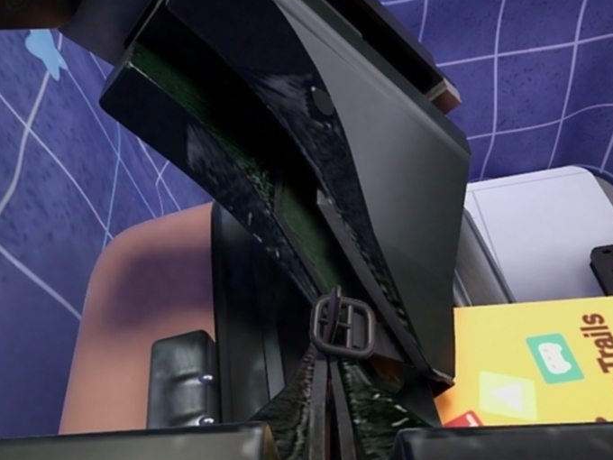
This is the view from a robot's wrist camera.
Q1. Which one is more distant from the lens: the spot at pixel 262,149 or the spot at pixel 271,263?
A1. The spot at pixel 271,263.

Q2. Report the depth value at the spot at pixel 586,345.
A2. Around 16.9 centimeters.

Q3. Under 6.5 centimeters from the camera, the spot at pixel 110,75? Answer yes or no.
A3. No.

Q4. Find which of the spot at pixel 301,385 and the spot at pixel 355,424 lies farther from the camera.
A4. The spot at pixel 301,385.

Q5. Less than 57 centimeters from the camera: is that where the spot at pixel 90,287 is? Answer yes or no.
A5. Yes.

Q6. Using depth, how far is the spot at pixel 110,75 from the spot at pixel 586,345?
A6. Around 18.1 centimeters.

